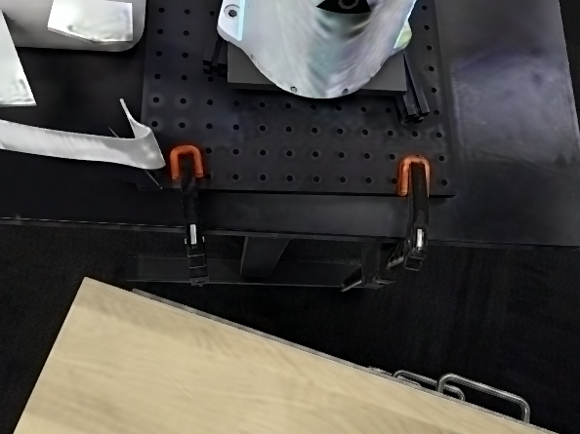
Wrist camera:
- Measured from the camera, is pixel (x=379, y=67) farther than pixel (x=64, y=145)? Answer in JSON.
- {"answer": true}
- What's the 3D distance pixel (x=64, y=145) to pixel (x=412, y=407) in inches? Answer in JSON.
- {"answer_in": 13.8}
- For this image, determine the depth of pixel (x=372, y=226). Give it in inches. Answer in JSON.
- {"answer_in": 17.7}
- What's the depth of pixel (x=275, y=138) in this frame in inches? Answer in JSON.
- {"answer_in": 17.9}
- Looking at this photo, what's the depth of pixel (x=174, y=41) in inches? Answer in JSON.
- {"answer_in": 18.5}
